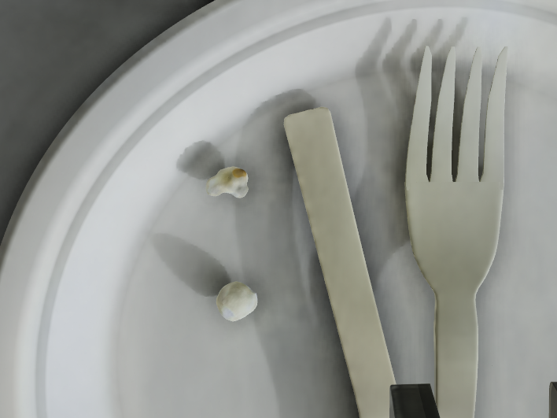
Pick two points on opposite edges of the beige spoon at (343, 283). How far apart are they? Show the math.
True span ≈ 1.1 cm
Opposite edges: (326, 288), (369, 278)
Apparent span = √((369 - 326)² + (288 - 278)²) = 44 px
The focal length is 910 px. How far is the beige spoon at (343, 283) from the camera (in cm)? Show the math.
Depth = focal length · true span / apparent span = 910 · 1.1 / 44 = 22.8 cm
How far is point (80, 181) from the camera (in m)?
0.216
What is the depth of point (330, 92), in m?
0.231
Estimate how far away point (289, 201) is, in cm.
23.6
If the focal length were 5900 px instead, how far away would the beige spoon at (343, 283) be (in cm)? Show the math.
Depth = focal length · true span / apparent span = 5900 · 1.1 / 44 = 147.5 cm
